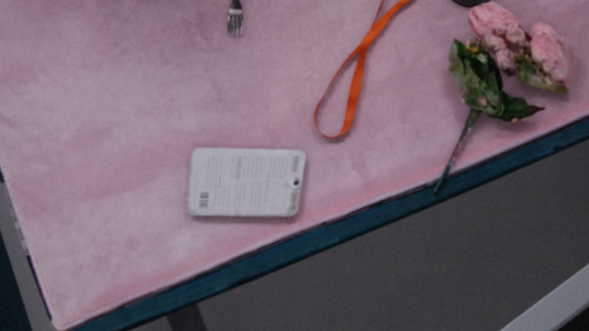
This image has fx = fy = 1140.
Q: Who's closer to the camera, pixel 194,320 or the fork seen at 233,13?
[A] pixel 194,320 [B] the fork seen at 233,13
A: B
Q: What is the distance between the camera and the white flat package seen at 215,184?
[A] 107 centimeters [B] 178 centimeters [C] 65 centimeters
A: B
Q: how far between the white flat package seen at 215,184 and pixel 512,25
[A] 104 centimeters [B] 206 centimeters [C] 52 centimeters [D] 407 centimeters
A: C
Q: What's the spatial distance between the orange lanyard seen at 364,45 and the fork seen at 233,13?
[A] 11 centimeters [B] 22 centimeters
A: B
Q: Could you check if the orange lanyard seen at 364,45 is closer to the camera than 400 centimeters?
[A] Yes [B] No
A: A
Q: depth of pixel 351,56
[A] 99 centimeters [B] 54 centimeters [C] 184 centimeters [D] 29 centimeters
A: C
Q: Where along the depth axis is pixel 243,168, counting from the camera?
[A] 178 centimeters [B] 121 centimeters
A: A
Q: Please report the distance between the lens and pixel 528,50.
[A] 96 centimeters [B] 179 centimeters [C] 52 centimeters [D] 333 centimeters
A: B
